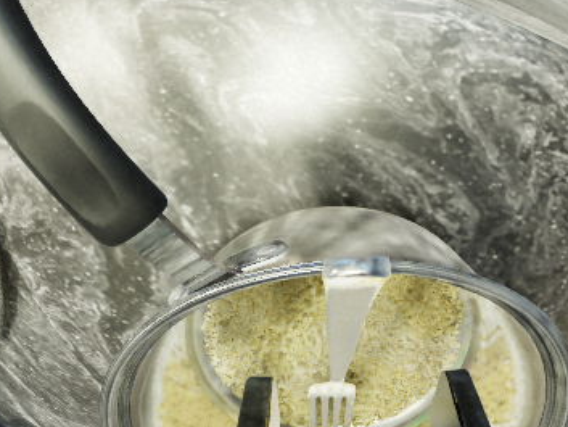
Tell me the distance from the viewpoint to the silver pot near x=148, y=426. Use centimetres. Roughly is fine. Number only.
14
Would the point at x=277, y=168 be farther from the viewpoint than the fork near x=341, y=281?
Yep.
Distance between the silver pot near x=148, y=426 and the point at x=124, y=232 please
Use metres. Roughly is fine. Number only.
0.10
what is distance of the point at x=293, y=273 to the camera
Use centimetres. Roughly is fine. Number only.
9
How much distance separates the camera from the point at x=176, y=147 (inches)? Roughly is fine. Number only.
7
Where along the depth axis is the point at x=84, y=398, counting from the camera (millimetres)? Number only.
248
